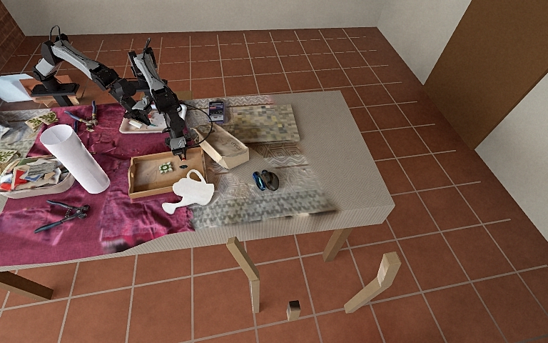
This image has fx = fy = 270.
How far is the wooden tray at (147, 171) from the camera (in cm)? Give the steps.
Real size ≈ 29.8 cm
Edges: (128, 178), (205, 166)
Size in the image = √((205 − 128)² + (178 − 166)²) = 78 px
Distance from the camera = focal length × real size ÷ size in the image = 270 × 29.8 ÷ 78 = 103.2 cm
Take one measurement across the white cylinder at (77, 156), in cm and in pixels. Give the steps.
Real size ≈ 9.0 cm
Edges: (66, 168), (86, 149)
Size in the image = √((86 − 66)² + (168 − 149)²) = 28 px
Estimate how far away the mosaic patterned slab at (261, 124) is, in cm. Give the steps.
Real size ≈ 29.5 cm
Edges: (234, 126), (295, 123)
Size in the image = √((295 − 234)² + (126 − 123)²) = 61 px
Distance from the camera = focal length × real size ÷ size in the image = 270 × 29.5 ÷ 61 = 130.6 cm
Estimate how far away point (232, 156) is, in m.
1.067
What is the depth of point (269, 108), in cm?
137.1
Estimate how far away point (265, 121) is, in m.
1.308
